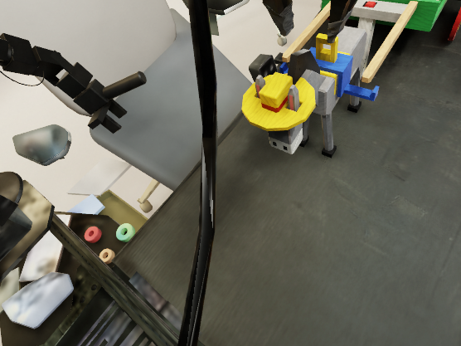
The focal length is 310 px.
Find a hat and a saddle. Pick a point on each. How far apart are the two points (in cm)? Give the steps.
Hat: at (272, 97), depth ≈ 28.3 cm
Saddle: at (335, 63), depth ≈ 37.2 cm
Offset across the image ≈ 10.6 cm
Depth offset = 37.2 − 28.3 = 8.9 cm
Straight-line distance = √(offset across the image² + depth offset²) = √(10.6² + 8.9²) = 13.8 cm
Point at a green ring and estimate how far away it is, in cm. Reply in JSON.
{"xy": [126, 237], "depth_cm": 64.3}
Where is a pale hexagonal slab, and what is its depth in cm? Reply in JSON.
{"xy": [51, 286], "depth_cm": 61.3}
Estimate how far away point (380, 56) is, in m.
0.365
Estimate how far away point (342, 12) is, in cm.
25.5
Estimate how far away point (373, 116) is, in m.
0.497
